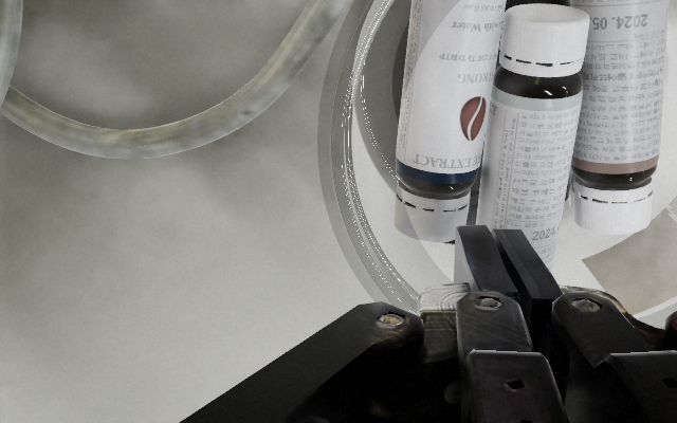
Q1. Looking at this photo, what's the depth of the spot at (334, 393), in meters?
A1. The distance from the camera to the spot at (334, 393) is 0.106 meters.

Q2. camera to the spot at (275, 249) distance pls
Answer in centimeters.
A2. Relative to the camera, the spot at (275, 249) sits at a depth of 25.2 centimeters.

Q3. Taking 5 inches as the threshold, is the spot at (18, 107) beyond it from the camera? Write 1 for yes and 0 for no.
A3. 1

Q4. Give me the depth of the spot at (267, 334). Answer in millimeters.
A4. The spot at (267, 334) has a depth from the camera of 264 millimeters.

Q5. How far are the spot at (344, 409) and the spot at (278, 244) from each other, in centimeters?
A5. The direct distance between the spot at (344, 409) and the spot at (278, 244) works out to 13.4 centimeters.

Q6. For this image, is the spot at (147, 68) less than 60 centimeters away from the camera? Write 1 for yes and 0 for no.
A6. 1

